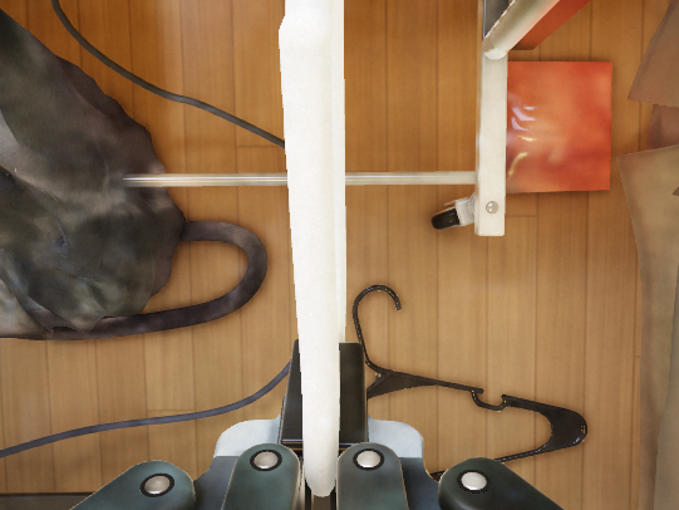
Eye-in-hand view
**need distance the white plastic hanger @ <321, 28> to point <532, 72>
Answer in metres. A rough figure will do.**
Approx. 0.77 metres.

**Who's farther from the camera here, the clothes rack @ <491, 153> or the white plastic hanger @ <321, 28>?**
The clothes rack.

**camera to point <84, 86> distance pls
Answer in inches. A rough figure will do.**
Approx. 29 inches.

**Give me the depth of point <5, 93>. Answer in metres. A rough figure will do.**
Approx. 0.52 metres.

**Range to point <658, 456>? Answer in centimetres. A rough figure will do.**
Approx. 79 centimetres.

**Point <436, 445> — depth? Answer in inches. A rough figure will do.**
Approx. 34 inches.

